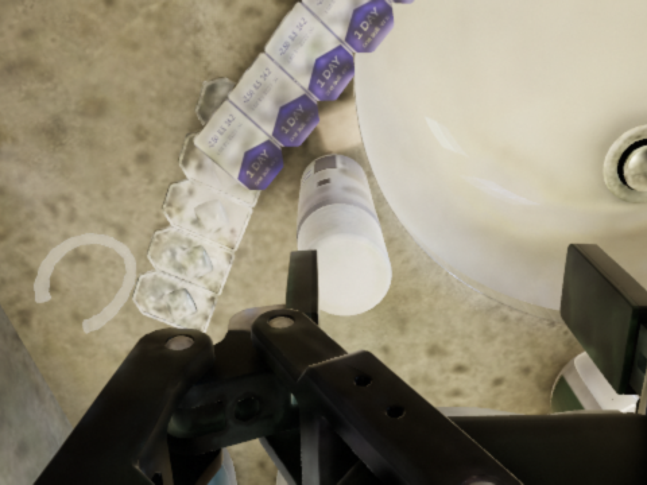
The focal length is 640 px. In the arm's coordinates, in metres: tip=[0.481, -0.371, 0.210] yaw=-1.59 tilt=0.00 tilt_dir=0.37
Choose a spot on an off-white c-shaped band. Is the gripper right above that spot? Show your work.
Off-white c-shaped band: pixel (41, 293)
Spot straight below the gripper: (367, 114)
Error right in the image ≈ -0.189 m
Error up in the image ≈ -0.082 m
Image right, in the arm's axes = (cos(yaw), sin(yaw)) = (cos(-1.59), sin(-1.59)) = (-0.019, -1.000)
Image up, in the arm's axes = (-sin(yaw), cos(yaw)) = (1.000, -0.019)
Move = error right × image right + error up × image up = -0.189 × (-0.019, -1.000) + (-0.082) × (1.000, -0.019) = (-0.078, 0.191) m
Target = tip + move = (0.481, -0.371) + (-0.078, 0.191) = (0.403, -0.180) m
Distance to move = √((-0.078)² + 0.191²) = 0.206 m
Lined up (within 0.02 m)? 0.206 ≥ 0.02, so no
